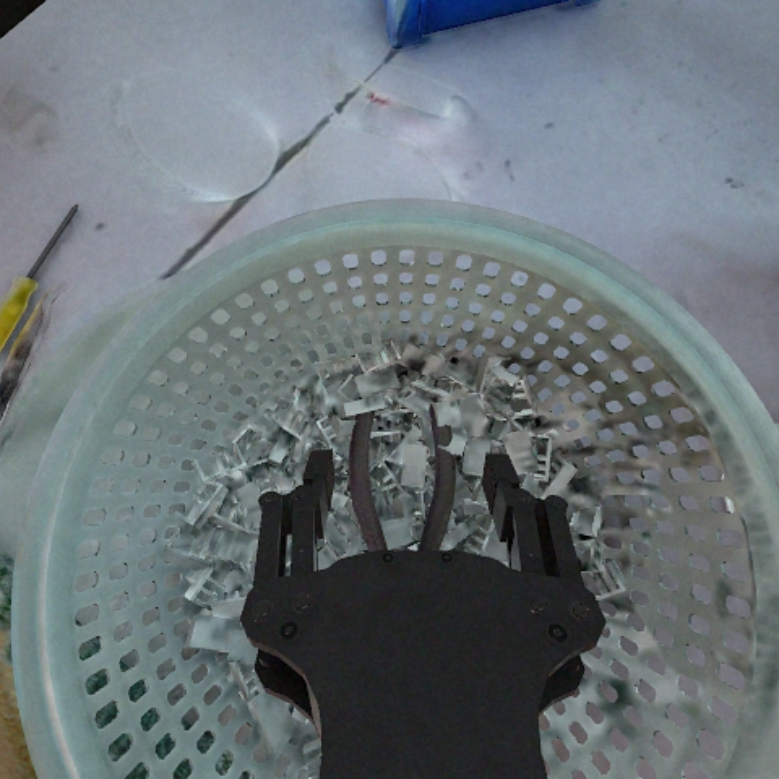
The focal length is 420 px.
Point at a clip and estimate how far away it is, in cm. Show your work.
Location: (469, 411)
Endpoints: (468, 396), (479, 436)
Span in pixels = √((479 - 468)² + (436 - 396)²) = 41 px
True span ≈ 2.0 cm
Distance = focal length · true span / span in pixels = 420 · 2.0 / 41 = 20.5 cm
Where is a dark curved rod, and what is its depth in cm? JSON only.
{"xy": [364, 492], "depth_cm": 19.5}
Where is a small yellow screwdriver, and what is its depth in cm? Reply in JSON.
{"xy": [7, 317], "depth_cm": 23.3}
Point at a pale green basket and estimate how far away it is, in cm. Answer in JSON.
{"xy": [776, 627], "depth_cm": 13.1}
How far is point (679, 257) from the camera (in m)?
0.249
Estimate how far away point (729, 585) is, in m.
0.142
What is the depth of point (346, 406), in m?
0.201
